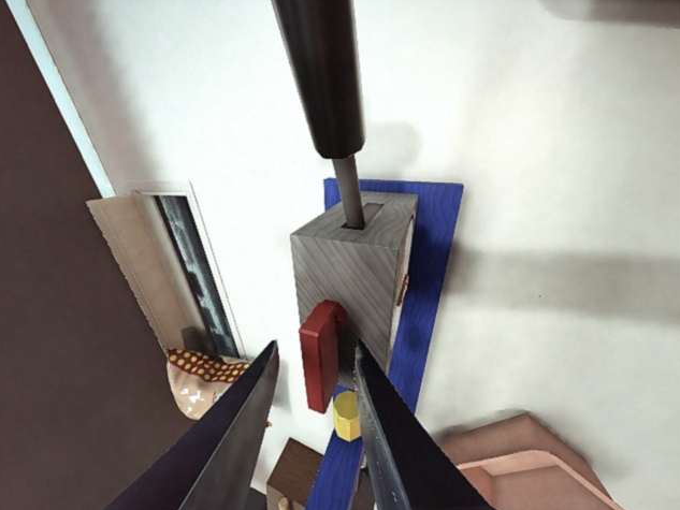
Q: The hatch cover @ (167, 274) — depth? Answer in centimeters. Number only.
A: 36.9
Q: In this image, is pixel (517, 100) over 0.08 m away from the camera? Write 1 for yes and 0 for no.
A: 1
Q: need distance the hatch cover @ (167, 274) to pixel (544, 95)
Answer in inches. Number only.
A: 18.7
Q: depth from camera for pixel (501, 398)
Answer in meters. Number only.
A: 0.253
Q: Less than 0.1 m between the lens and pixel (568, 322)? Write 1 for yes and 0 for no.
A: 0
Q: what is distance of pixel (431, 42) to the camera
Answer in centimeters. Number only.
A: 15.4
